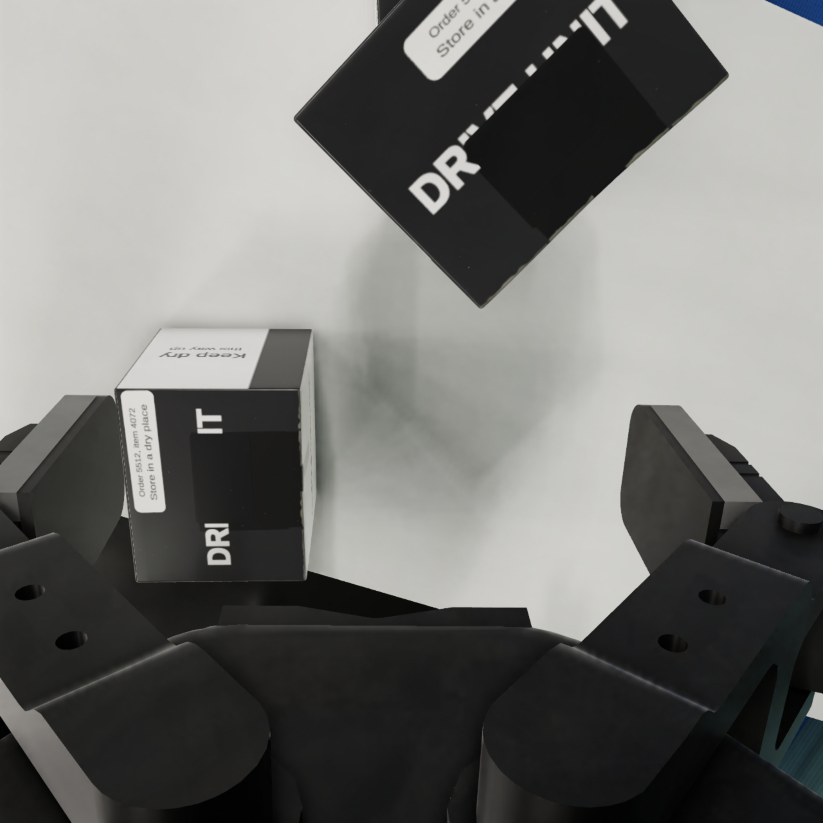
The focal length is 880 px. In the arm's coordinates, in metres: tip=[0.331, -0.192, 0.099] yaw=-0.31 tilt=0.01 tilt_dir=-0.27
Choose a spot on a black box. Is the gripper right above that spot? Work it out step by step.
Black box: pixel (182, 461)
Where the gripper would land: (371, 276)
Offset right in the picture ~ -0.049 m
Offset up in the picture ~ -0.038 m
Picture right, in the arm's axes = (cos(yaw), sin(yaw)) = (cos(-0.31), sin(-0.31)) = (0.952, -0.305)
Picture up, in the arm's axes = (-sin(yaw), cos(yaw)) = (0.305, 0.952)
Move = offset right * picture right + offset up * picture up = -0.049 * (0.952, -0.305) + (-0.038) * (0.305, 0.952) = (-0.058, -0.021) m
Target = tip + move = (0.331, -0.192) + (-0.058, -0.021) = (0.273, -0.213) m
Distance to move = sqrt((-0.058)**2 + (-0.021)**2) = 0.062 m
Lined up (within 0.02 m)? 0.062 >= 0.02, so no
